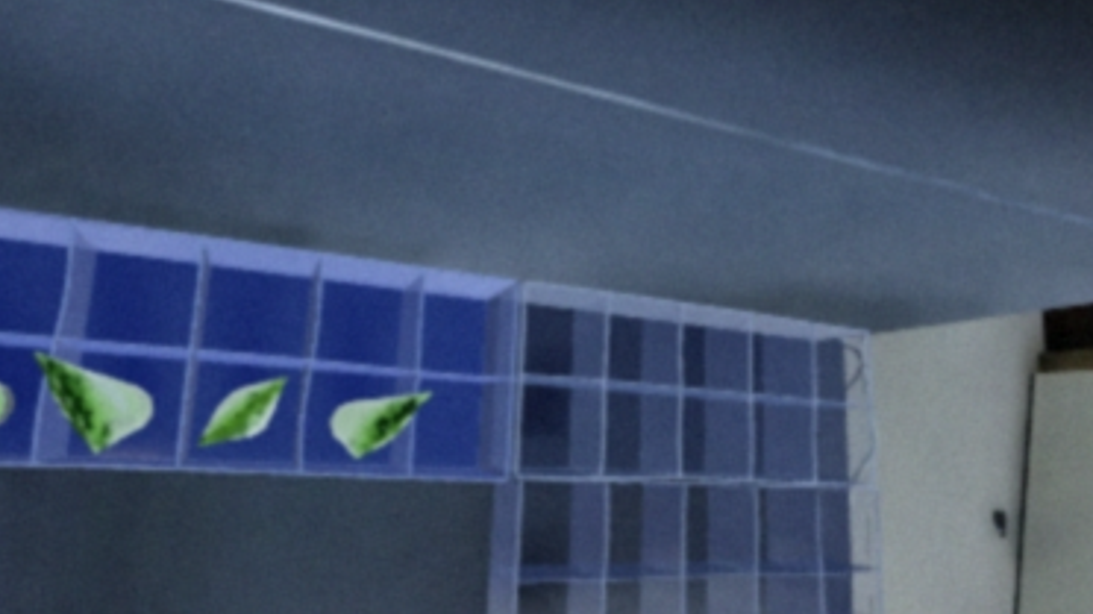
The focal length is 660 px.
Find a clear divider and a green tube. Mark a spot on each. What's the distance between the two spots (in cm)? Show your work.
Clear divider: pixel (650, 368), depth ≈ 51.5 cm
Green tube: pixel (374, 433), depth ≈ 30.6 cm
Difference across the image ≈ 17.3 cm
Depth difference = 51.5 − 30.6 = 20.9 cm
Total distance = √(difference across the image² + depth difference²) = √(17.3² + 20.9²) = 27.1 cm
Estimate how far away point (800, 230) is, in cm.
31.5
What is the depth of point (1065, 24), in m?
0.157
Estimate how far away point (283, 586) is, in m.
0.411
